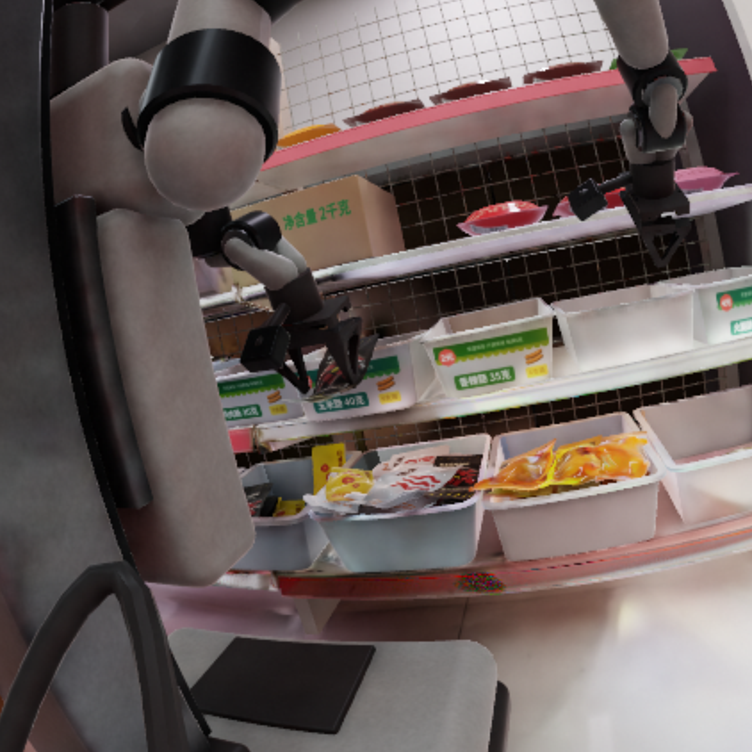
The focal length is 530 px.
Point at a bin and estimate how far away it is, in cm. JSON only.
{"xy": [353, 539], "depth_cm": 74.0}
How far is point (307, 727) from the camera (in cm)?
40.2
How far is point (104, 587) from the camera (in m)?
0.215
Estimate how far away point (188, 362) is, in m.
0.363
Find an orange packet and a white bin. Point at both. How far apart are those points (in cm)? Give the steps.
Orange packet: at (622, 467), depth: about 69.4 cm
White bin: at (460, 364), depth: about 75.9 cm
Offset in the image plane: about 27.8 cm
Depth offset = 75.9 - 69.4 = 6.5 cm
Total distance = sqrt(offset in the image plane^2 + depth offset^2) = sqrt(27.8^2 + 6.5^2) = 28.5 cm
